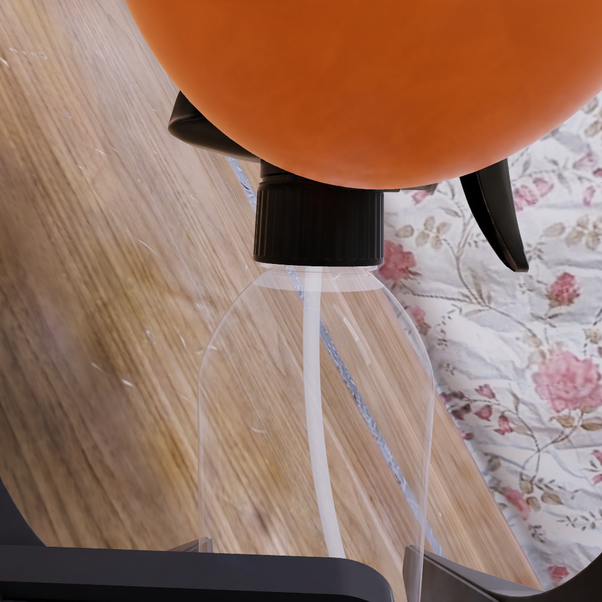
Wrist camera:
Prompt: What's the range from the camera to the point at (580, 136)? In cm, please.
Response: 54.3 cm

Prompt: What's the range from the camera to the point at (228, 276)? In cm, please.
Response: 35.5 cm

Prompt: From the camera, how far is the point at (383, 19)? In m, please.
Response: 0.040 m

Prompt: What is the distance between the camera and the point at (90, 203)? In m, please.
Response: 0.270 m

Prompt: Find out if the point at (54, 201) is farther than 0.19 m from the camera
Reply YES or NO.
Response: YES

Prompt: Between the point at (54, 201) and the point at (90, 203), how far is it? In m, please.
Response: 0.024 m

